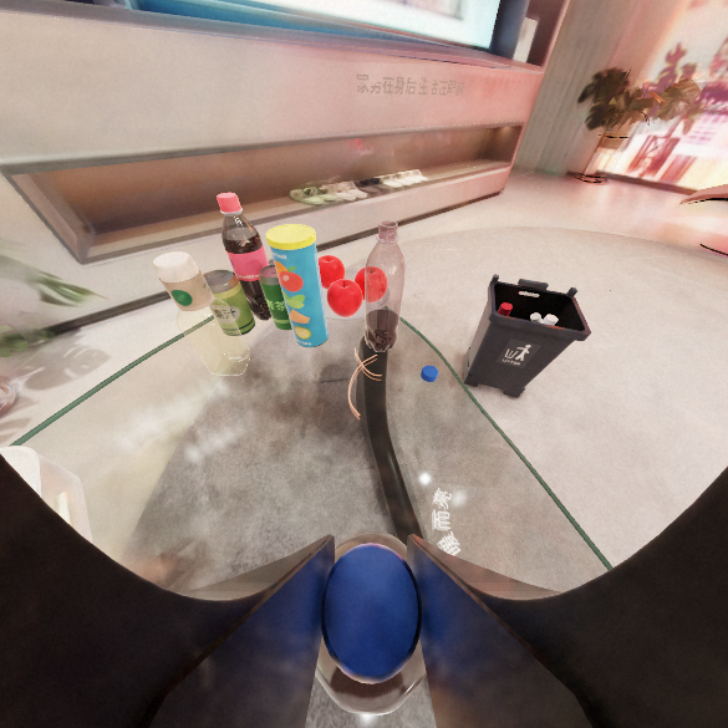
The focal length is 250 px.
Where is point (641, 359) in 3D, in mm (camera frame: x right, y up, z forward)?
(1150, 33, 998)

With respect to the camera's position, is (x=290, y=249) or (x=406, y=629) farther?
(x=290, y=249)

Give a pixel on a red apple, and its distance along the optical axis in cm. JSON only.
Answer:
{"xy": [346, 295], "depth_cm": 50.3}

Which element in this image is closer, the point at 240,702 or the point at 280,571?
the point at 240,702

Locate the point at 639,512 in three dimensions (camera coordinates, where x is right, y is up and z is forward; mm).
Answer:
(722, -378, 628)

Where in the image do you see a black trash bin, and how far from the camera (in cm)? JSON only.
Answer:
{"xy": [504, 357], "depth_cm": 76.9}

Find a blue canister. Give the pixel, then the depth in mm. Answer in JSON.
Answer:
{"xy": [296, 295], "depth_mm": 414}

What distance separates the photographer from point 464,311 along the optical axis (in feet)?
4.024

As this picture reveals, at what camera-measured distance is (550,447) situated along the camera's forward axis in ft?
2.463

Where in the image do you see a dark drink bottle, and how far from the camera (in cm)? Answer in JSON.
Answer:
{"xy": [247, 249], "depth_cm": 43.9}

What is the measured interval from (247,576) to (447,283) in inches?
60.61

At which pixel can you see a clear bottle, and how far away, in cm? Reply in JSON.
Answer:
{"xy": [382, 295], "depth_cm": 38.8}

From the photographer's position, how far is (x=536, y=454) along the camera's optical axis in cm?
73.6

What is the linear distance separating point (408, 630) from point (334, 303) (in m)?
0.493

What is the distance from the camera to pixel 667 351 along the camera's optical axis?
1.025 metres

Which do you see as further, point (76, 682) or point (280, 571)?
point (280, 571)

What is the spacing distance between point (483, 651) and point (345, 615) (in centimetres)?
4.9

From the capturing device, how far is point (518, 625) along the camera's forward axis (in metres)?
0.030

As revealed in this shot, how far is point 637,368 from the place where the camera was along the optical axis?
961 mm

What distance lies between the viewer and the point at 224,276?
46.5cm

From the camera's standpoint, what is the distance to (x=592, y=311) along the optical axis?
1.220 metres

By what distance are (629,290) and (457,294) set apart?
0.971 m
